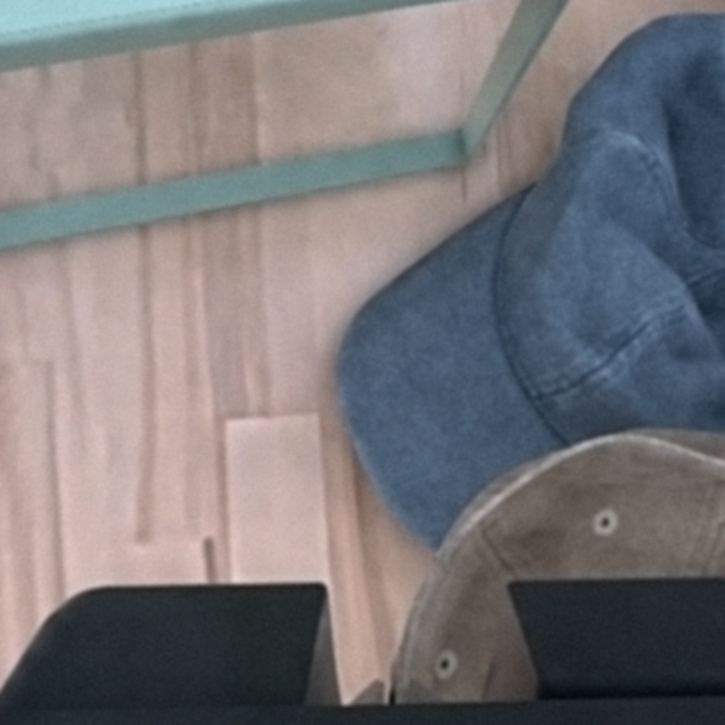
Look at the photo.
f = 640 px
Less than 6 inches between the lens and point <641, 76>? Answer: No.
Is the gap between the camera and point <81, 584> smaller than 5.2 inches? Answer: No.
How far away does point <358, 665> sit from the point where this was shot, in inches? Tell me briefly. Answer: 11 inches.
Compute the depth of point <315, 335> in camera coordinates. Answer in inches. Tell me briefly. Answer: Depth: 11 inches.
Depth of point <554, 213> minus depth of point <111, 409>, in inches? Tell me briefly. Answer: -2 inches, approximately.
